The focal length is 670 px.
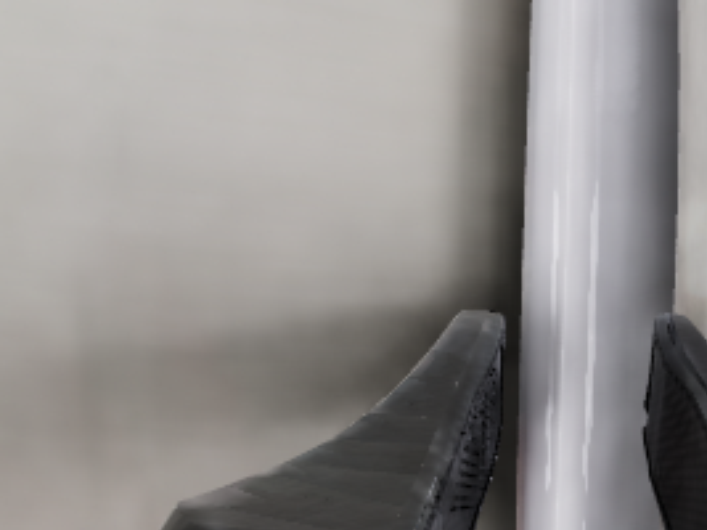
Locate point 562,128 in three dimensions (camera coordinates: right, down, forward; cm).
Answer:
(3.9, -2.5, 11.8)

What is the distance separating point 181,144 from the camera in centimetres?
12.3

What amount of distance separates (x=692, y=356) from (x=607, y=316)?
4.2cm

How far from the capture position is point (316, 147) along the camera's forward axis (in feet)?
0.414

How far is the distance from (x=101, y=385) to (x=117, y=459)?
0.59 inches

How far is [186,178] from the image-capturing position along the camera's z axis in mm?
123

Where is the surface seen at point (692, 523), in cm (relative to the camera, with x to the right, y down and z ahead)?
(4.5, 3.8, 8.0)

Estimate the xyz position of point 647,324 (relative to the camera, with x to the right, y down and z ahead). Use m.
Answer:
(0.063, 0.014, 0.135)

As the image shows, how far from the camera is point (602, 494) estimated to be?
0.447 feet

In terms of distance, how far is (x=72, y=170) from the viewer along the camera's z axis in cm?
12.0

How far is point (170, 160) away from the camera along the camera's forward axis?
0.123 meters

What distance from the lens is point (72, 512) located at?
0.409ft

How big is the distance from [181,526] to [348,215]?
0.254 ft

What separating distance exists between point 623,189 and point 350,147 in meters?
0.058

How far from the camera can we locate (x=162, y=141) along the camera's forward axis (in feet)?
0.401

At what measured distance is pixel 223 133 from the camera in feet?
0.406
